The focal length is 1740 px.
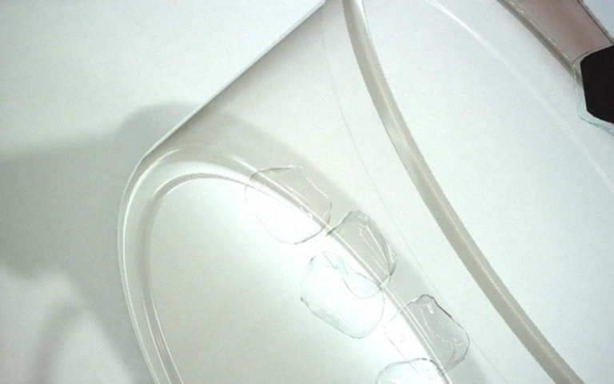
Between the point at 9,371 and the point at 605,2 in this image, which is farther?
the point at 605,2

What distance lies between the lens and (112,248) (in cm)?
37.0

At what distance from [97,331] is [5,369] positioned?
3.4 centimetres

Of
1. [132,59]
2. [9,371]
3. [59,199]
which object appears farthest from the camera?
[132,59]

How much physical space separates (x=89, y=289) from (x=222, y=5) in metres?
0.162

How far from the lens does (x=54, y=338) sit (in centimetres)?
33.4

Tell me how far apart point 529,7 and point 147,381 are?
453 millimetres

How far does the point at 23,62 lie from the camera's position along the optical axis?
0.388m

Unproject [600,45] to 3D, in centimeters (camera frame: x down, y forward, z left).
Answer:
(-7.0, 83.0, -14.0)

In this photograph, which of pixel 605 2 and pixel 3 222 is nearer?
pixel 3 222

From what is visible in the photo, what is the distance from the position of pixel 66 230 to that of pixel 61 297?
21 mm

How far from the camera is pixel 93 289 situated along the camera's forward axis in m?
0.355

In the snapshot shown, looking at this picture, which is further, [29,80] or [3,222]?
[29,80]

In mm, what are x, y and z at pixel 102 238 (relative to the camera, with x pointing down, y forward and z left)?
(10, 369, 43)

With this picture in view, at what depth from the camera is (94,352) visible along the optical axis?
0.342 m

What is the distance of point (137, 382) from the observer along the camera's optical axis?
1.139ft

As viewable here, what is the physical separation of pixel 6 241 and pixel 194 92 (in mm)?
117

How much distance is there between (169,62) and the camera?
446mm

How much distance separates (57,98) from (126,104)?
2.7 centimetres

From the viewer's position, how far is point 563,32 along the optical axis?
2.585 ft

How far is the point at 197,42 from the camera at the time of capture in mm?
468

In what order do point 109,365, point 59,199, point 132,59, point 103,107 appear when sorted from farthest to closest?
point 132,59
point 103,107
point 59,199
point 109,365

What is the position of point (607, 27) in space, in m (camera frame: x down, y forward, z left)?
(-0.081, 0.861, -0.148)
